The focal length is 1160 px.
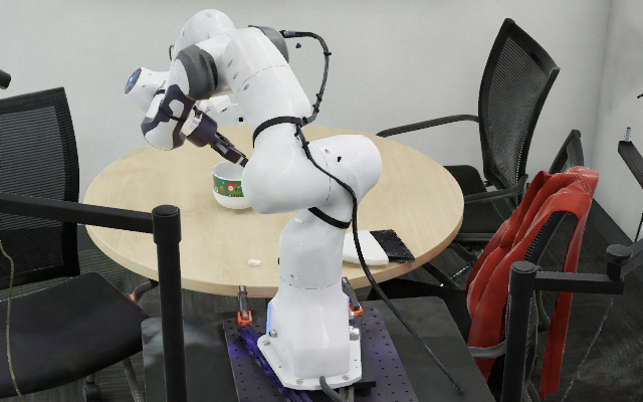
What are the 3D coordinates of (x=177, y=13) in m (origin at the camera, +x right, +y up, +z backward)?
(-0.472, 0.614, -3.813)

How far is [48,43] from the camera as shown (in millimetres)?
3783

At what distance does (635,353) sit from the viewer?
3.55m

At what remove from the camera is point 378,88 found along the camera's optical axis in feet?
13.29

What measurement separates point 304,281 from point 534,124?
4.192 feet

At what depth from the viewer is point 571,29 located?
407.8 centimetres

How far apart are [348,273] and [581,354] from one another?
1.32 m

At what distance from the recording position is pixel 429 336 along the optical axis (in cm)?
221.8

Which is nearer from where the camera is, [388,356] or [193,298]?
[388,356]

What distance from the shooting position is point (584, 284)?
5.675 ft

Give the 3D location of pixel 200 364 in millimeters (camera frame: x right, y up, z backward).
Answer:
(-221, -298, -2122)

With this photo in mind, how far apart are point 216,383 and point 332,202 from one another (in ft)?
1.30

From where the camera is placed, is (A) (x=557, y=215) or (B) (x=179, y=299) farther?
(A) (x=557, y=215)

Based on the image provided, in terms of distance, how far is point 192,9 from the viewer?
3.82 meters

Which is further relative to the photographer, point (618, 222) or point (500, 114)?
point (618, 222)

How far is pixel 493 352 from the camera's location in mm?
2397

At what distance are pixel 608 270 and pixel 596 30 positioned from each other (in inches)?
99.71
